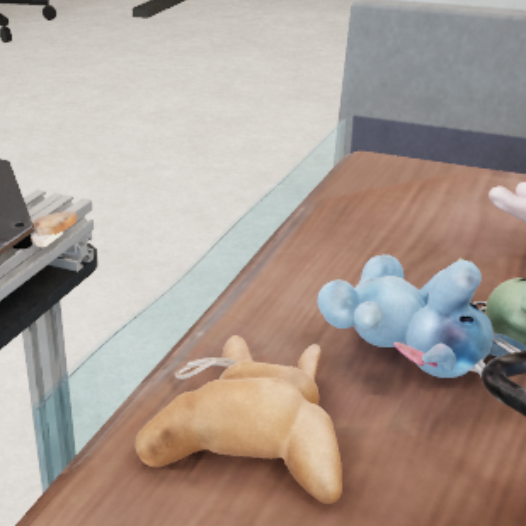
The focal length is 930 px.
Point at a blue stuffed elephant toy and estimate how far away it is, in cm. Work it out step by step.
Position in the image: (462, 343)
Opposite edges: (320, 310), (490, 321)
Size in the image = √((490 − 320)² + (321 − 310)²) = 170 px
Physical size ≈ 7.1 cm
Distance from the camera = focal length × physical size / size in the image = 930 × 7.1 / 170 = 38.8 cm
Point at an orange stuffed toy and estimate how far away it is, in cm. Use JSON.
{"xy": [264, 397], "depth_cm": 34.6}
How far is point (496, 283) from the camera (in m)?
0.48
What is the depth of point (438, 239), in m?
0.52
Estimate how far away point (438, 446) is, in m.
0.36
